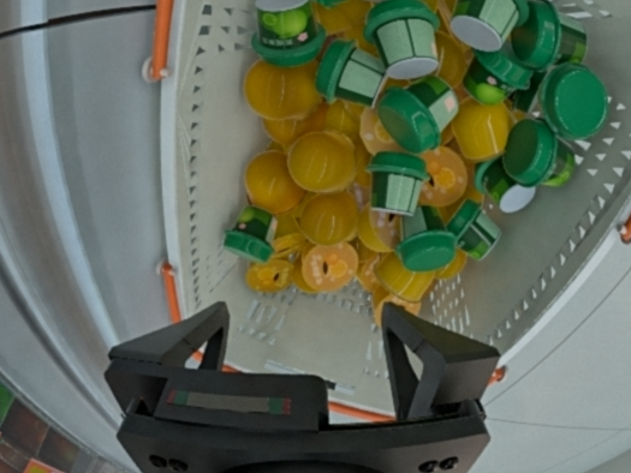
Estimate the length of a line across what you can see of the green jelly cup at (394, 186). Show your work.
Actual span ≈ 5.0 cm
Opposite edges: (391, 212), (400, 152)
Span in pixels = √((400 - 391)² + (212 - 152)²) = 61 px
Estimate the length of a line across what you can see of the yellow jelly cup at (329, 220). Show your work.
Actual span ≈ 5.3 cm
Opposite edges: (326, 194), (333, 245)
Span in pixels = √((333 - 326)² + (245 - 194)²) = 51 px
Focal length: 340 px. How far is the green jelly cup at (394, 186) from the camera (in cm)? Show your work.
Distance from the camera = focal length · actual span / span in pixels = 340 · 5.0 / 61 = 27.9 cm
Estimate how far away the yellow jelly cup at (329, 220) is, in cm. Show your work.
Distance from the camera = focal length · actual span / span in pixels = 340 · 5.3 / 51 = 35.3 cm
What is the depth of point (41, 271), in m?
0.152
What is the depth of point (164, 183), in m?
0.239
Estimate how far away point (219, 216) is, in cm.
33.2
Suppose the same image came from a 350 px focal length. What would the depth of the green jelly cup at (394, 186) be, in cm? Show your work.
Distance from the camera = focal length · actual span / span in pixels = 350 · 5.0 / 61 = 28.7 cm
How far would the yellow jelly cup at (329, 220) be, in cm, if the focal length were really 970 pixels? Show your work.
Distance from the camera = focal length · actual span / span in pixels = 970 · 5.3 / 51 = 100.8 cm
